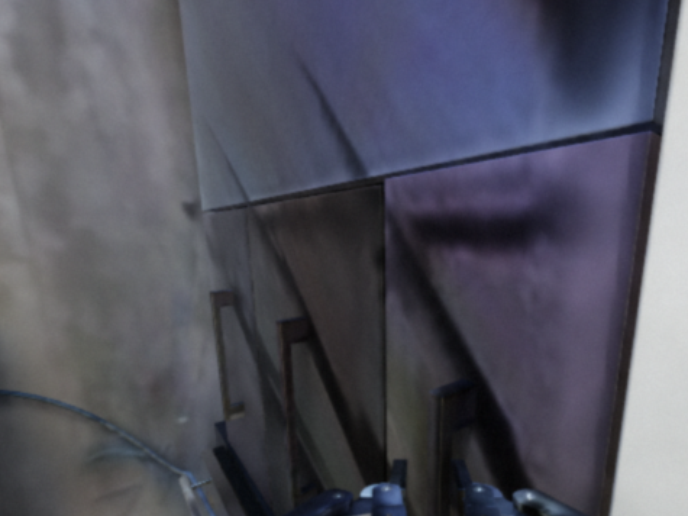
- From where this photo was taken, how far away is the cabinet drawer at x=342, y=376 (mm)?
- roughly 313 millimeters
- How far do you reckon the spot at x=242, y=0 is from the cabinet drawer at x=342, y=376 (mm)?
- roughly 408 millimeters
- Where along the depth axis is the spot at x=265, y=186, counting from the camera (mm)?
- roughly 445 millimeters
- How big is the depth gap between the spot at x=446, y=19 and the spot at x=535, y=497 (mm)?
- roughly 83 millimeters
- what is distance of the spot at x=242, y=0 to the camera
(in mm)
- roughly 462 millimeters
